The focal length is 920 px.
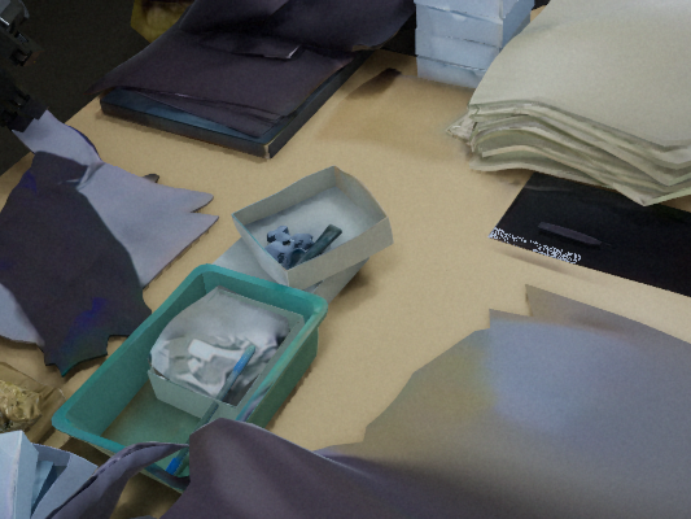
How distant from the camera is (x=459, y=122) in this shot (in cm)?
125.0

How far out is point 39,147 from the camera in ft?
3.983

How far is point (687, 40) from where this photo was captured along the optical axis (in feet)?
3.815

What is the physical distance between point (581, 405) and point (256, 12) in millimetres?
809

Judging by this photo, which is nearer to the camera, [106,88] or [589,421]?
[589,421]

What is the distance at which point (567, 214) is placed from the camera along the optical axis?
1095 millimetres

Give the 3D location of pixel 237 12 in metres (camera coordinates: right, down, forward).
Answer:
(-0.165, -0.379, 1.414)

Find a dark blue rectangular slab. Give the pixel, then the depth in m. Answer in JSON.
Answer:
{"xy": [153, 112], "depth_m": 1.308}

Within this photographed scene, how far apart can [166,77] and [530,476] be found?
827 millimetres

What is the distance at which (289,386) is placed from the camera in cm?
93.1

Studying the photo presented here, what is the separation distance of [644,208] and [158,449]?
63.4cm

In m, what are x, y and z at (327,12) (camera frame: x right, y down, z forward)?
(-0.027, -0.363, 1.354)

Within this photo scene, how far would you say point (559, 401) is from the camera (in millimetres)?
892

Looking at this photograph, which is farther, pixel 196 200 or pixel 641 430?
pixel 196 200

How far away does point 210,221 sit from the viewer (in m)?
1.143

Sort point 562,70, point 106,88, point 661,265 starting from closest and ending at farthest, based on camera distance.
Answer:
point 661,265, point 562,70, point 106,88

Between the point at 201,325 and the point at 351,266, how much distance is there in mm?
189

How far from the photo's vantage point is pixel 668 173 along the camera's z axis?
1.040 m
